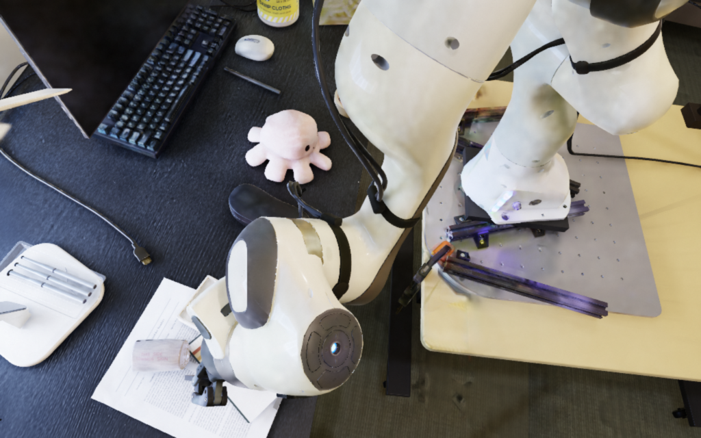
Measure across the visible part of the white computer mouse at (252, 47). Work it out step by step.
Actual size ≈ 9.2 cm
Edge pixels: (235, 47), (273, 47)
Size in the image = 273 − 235 = 38 px
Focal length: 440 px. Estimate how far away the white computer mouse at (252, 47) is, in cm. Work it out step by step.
Distance = focal length × actual size / size in the image = 440 × 9.2 / 38 = 106.5 cm
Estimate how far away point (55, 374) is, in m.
0.71
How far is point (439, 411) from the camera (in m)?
1.42
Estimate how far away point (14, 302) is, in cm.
74.7
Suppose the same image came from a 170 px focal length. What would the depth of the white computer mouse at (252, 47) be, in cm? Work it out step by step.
Distance = focal length × actual size / size in the image = 170 × 9.2 / 38 = 41.2 cm
